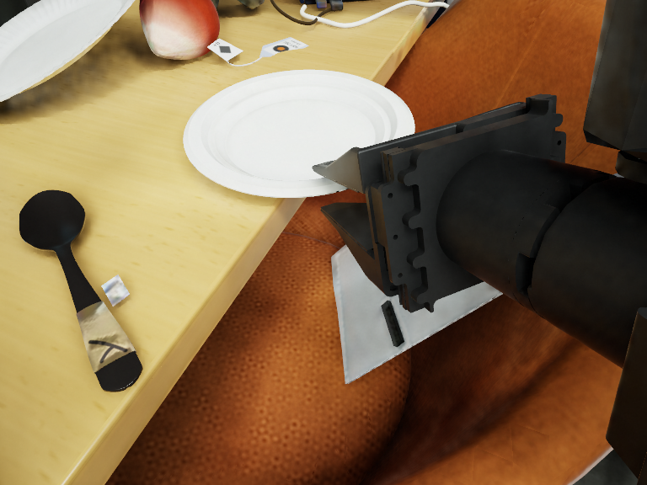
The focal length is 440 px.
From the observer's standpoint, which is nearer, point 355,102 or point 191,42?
point 355,102

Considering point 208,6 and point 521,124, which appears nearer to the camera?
point 521,124

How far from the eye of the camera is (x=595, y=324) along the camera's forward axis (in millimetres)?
127

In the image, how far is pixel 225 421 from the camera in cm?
47.2

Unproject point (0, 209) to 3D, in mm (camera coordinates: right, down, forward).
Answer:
(-218, -22, 296)

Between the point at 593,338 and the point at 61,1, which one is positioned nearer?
the point at 593,338

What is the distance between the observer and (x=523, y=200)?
15.4 centimetres

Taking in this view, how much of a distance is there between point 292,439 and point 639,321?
42.8 centimetres

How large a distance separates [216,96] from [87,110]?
121 mm

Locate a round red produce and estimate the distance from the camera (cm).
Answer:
[191, 36], 41.5 cm

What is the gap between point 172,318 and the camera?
0.231 meters

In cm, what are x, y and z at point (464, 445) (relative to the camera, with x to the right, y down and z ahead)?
(8.5, 12.2, 26.3)

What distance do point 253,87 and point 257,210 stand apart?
14.4cm

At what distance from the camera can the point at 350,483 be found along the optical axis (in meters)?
0.443

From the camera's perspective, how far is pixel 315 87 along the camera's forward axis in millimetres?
382

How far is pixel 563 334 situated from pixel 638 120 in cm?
23.2

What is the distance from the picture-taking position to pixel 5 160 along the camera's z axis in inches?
13.19

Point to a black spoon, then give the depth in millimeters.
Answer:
[119, 361], 209 millimeters

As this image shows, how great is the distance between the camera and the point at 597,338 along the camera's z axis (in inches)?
5.09
